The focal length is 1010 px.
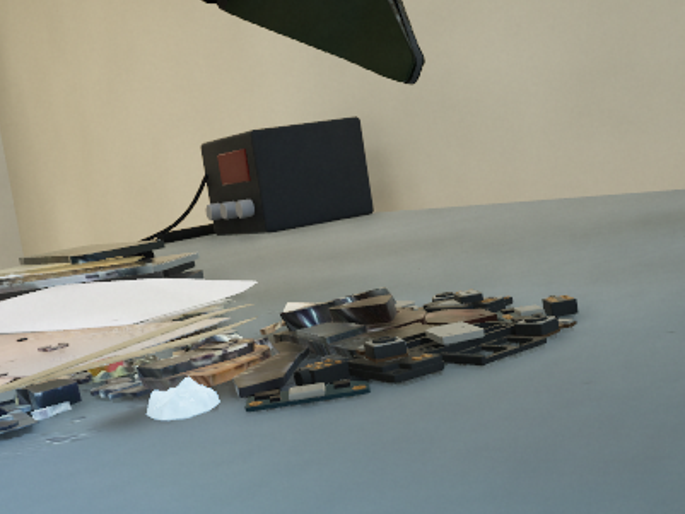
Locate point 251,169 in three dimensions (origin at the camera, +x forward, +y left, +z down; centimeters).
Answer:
(102.1, 9.1, -8.8)

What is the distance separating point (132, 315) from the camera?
46.2 centimetres

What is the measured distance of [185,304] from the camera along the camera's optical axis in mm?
470

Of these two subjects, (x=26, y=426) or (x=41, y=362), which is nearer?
(x=26, y=426)

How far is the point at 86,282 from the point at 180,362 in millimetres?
312

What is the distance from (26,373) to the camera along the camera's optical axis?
33.8 centimetres

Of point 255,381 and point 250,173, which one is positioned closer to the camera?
point 255,381

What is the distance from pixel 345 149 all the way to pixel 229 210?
0.138 m

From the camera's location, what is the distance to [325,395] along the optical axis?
0.783 ft

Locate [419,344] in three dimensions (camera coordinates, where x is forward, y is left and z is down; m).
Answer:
(0.282, -0.021, 0.024)

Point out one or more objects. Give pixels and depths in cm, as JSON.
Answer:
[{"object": "white sheet", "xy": [120, 306], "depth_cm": 49.7}, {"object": "black phone component", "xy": [526, 340], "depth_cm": 26.8}, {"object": "beige tweezers", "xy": [16, 385], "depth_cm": 27.9}]

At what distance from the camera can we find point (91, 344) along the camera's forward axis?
385mm

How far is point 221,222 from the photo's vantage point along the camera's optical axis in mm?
1112

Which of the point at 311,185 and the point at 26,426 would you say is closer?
the point at 26,426

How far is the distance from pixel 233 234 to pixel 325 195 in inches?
4.71

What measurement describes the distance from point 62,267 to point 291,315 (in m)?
0.348

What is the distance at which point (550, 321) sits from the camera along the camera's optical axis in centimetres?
27.4

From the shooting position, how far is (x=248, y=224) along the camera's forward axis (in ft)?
3.449
